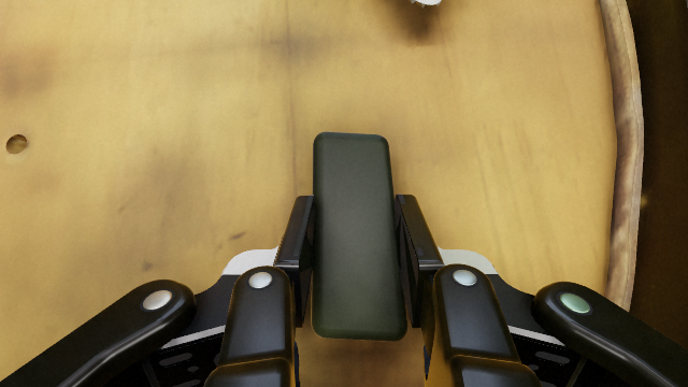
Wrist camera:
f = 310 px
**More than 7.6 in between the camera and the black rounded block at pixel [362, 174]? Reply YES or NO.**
NO

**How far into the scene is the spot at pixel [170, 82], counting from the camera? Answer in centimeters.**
14.1 cm, roughly.

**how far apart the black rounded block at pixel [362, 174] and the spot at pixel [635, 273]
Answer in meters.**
Straight line: 0.103 m.

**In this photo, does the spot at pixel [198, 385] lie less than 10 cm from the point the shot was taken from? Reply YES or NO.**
YES

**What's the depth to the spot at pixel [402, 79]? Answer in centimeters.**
Estimated at 14.1 cm.

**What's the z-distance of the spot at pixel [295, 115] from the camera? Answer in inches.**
The camera is 5.4 in from the spot at pixel [295, 115].

